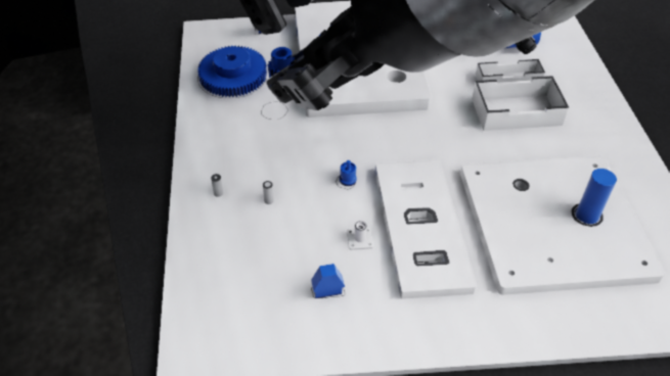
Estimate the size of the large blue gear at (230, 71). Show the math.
Actual size ≈ 6.3 cm
Edge pixels: (197, 71), (266, 71)
Apparent size = 266 - 197 = 69 px
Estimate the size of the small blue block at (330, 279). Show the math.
Actual size ≈ 2.1 cm
Edge pixels: (312, 283), (342, 278)
Apparent size = √((342 - 312)² + (283 - 278)²) = 30 px
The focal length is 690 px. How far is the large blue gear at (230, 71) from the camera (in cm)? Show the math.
Distance = focal length × actual size / apparent size = 690 × 6.3 / 69 = 63.0 cm
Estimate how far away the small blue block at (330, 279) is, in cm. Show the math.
Distance = focal length × actual size / apparent size = 690 × 2.1 / 30 = 48.3 cm
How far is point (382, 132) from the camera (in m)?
0.58
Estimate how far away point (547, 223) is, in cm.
49.3
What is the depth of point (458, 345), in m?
0.44
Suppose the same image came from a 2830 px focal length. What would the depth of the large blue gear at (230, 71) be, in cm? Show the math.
Distance = focal length × actual size / apparent size = 2830 × 6.3 / 69 = 258.4 cm
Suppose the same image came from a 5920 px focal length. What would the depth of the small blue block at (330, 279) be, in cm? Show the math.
Distance = focal length × actual size / apparent size = 5920 × 2.1 / 30 = 414.4 cm
